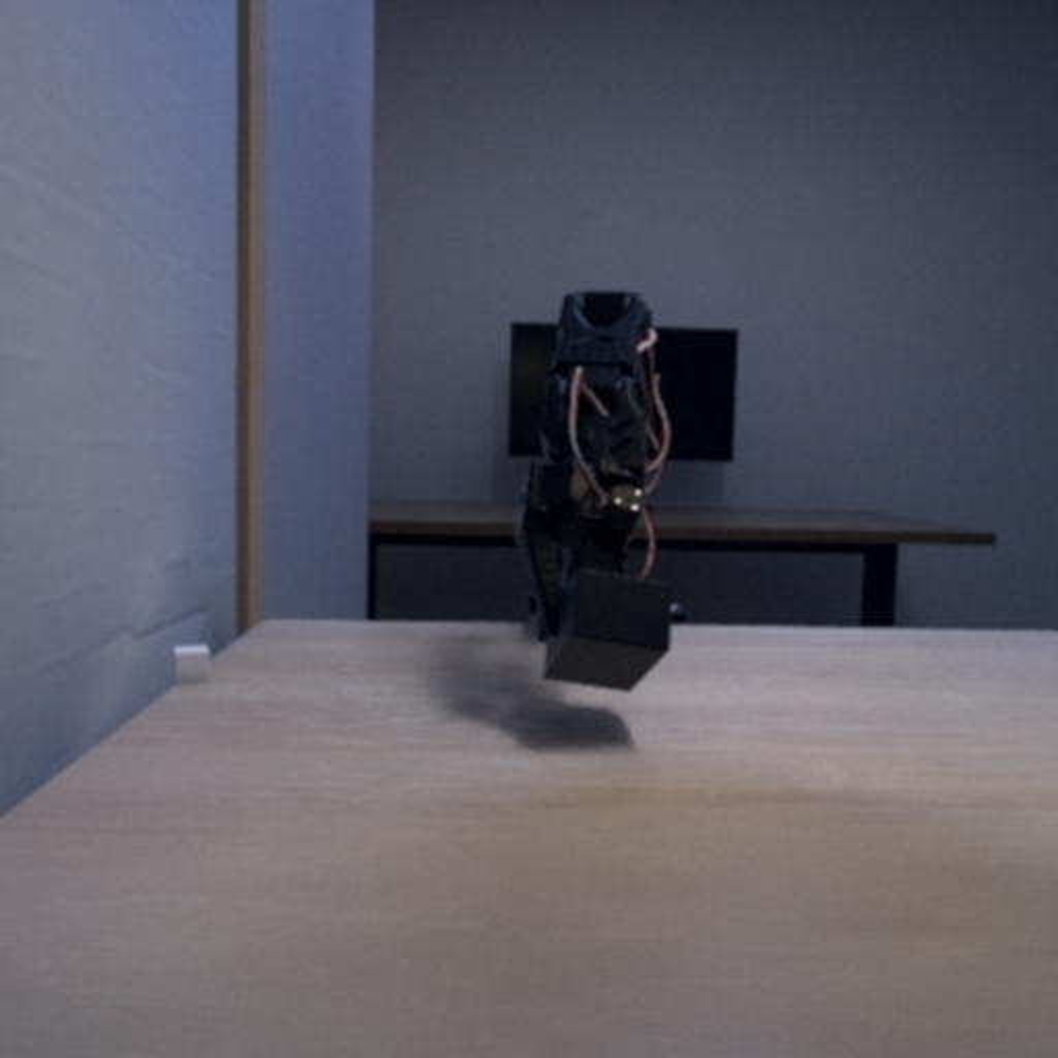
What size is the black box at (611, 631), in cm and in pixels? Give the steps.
Actual span ≈ 5.9 cm
Edge pixels: (560, 623), (671, 642)
Span in the image = √((671 - 560)² + (642 - 623)²) = 113 px
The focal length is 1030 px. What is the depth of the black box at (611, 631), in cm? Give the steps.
Distance from the camera = focal length × actual span / span in the image = 1030 × 5.9 / 113 = 53.8 cm
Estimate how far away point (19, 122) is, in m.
0.53
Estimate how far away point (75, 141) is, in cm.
59.8
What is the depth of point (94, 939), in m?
0.31
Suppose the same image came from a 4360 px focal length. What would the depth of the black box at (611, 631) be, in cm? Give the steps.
Distance from the camera = focal length × actual span / span in the image = 4360 × 5.9 / 113 = 227.6 cm
